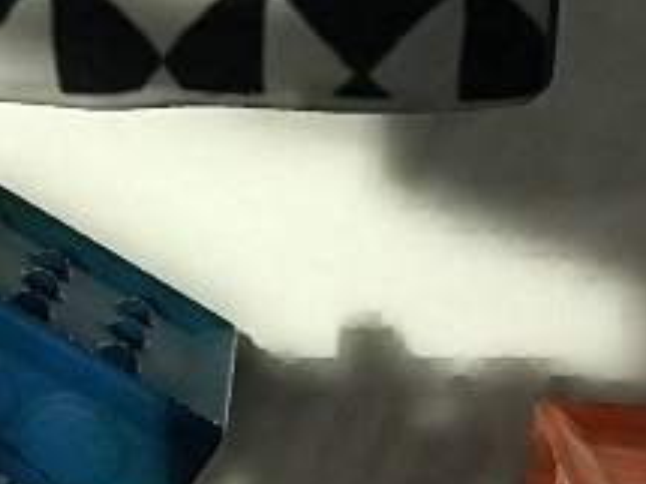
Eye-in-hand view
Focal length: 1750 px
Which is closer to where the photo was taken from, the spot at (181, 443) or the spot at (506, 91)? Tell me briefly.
The spot at (506, 91) is the nearer one.
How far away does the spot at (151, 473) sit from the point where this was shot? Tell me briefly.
It's about 267 mm away.
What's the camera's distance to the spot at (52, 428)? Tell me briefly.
Its depth is about 265 mm.
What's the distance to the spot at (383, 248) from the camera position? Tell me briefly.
About 312 mm from the camera.
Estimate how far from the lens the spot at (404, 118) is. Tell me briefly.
It's about 306 mm away.
